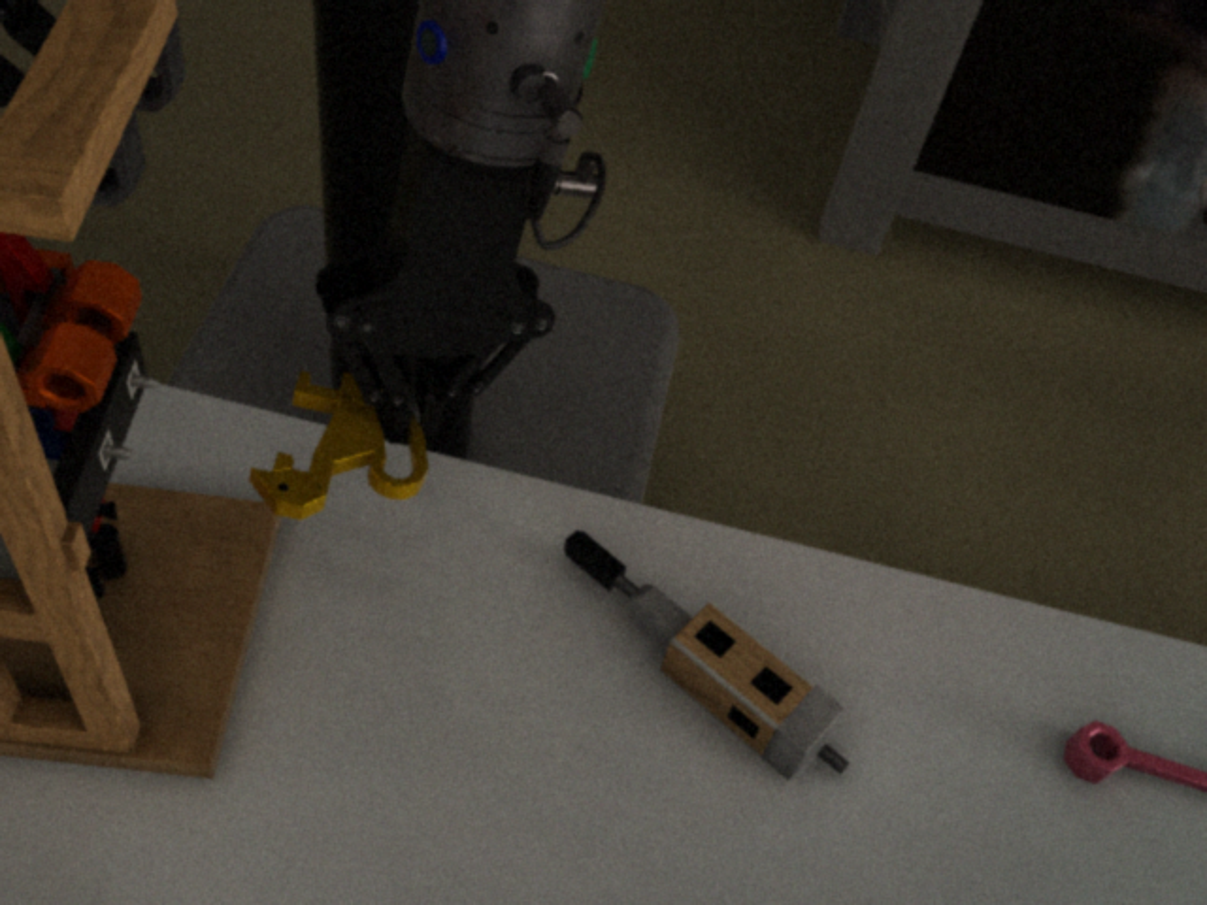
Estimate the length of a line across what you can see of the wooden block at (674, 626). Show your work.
Real size ≈ 15.3 cm
Endpoints: (567, 537), (845, 769)
Apparent size = √((845 − 567)² + (769 − 537)²) = 362 px
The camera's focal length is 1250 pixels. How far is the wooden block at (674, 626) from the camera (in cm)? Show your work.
Depth = focal length × real size ÷ apparent size = 1250 × 15.3 ÷ 362 = 52.8 cm
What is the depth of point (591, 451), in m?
1.228
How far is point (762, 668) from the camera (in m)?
0.520
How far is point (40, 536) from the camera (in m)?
0.360
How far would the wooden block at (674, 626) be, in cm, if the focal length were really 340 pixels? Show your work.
Depth = focal length × real size ÷ apparent size = 340 × 15.3 ÷ 362 = 14.4 cm
